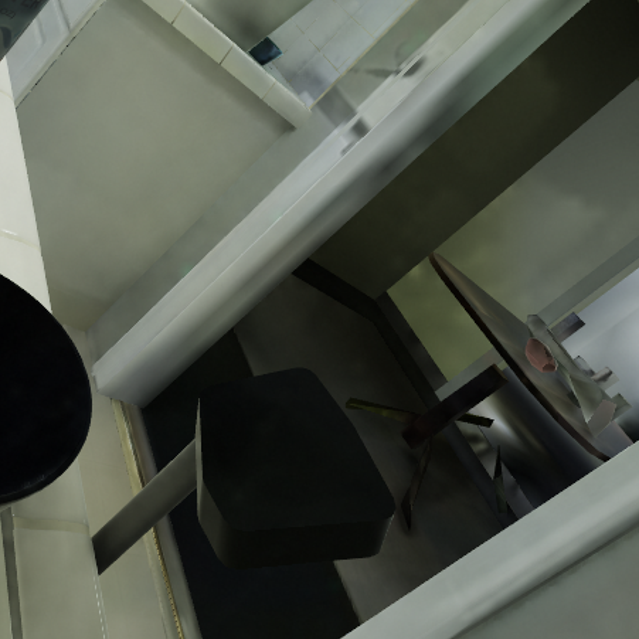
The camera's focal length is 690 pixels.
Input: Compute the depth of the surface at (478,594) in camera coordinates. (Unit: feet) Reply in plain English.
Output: Its depth is about 3.7 feet.
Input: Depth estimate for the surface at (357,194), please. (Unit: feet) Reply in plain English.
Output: 5.5 feet from the camera.
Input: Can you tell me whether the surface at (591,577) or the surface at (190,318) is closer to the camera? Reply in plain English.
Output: It's the surface at (591,577).
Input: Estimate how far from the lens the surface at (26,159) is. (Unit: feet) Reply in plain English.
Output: Depth: 4.9 feet.
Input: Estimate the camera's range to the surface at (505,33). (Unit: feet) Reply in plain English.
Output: It's 4.9 feet away.
